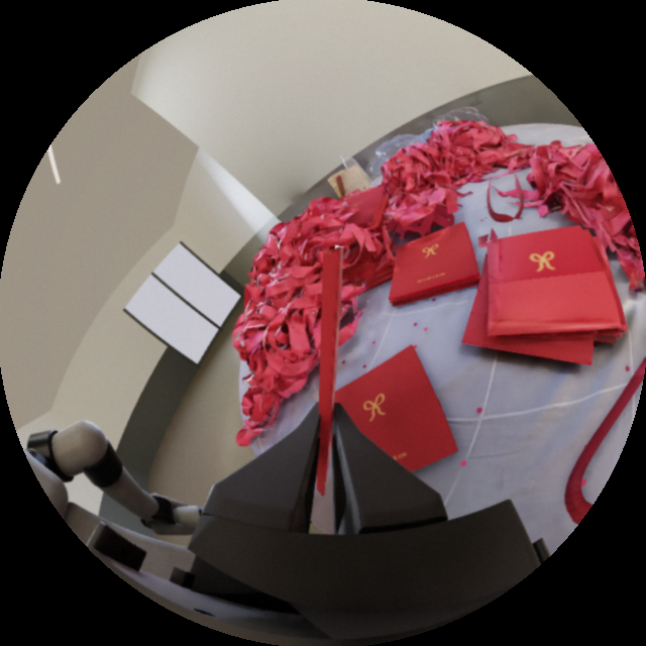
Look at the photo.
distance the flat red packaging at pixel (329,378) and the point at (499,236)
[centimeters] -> 35.2
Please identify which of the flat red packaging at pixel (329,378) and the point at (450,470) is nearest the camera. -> flat red packaging at pixel (329,378)
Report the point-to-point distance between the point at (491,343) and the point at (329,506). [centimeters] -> 24.2
